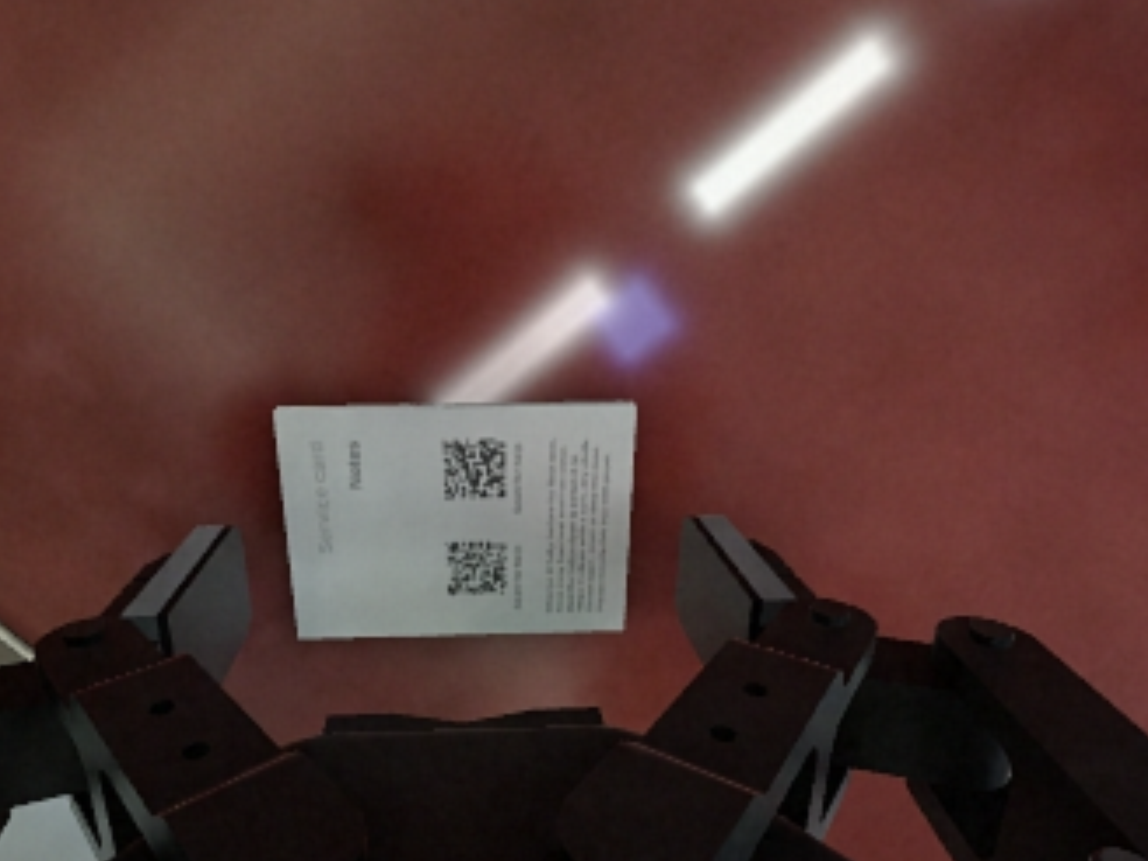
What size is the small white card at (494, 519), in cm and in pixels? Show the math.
Actual size ≈ 7.0 cm
Edge pixels: (287, 524), (629, 516)
Size in pixels = √((629 − 287)² + (524 − 516)²) = 342 px
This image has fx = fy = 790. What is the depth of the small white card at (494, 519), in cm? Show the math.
Depth = focal length × actual size ÷ size in pixels = 790 × 7.0 ÷ 342 = 16.2 cm
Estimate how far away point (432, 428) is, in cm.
15.5
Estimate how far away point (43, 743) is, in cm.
9.9
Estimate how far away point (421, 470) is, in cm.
15.8
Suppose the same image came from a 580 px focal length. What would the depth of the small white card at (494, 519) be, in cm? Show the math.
Depth = focal length × actual size ÷ size in pixels = 580 × 7.0 ÷ 342 = 11.9 cm
